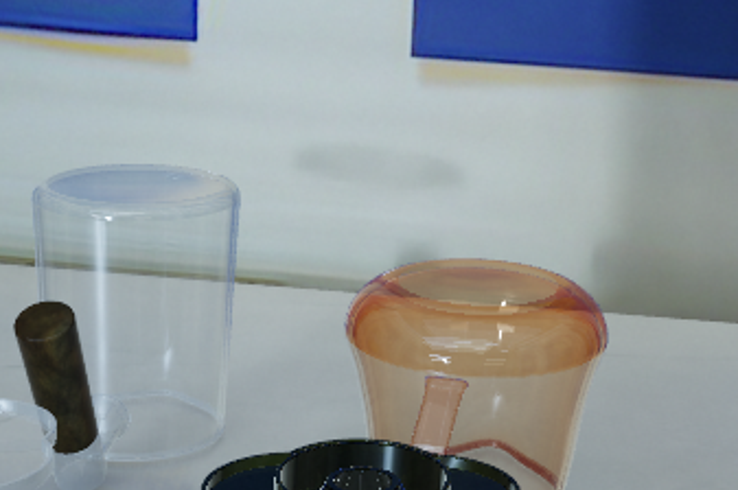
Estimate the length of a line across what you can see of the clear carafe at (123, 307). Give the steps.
Actual size: about 12.8 cm
Opposite edges: (112, 461), (134, 164)
Size in the image = sqrt((134 - 112)^2 + (461 - 164)^2) = 298 px
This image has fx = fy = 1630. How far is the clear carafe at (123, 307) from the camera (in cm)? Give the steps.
Distance from the camera = focal length * actual size / size in the image = 1630 * 12.8 / 298 = 70.0 cm
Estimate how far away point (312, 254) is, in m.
0.950
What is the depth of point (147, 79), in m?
0.945
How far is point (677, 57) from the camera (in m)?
0.898
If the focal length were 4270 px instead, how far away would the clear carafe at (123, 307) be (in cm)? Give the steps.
Distance from the camera = focal length * actual size / size in the image = 4270 * 12.8 / 298 = 183.4 cm
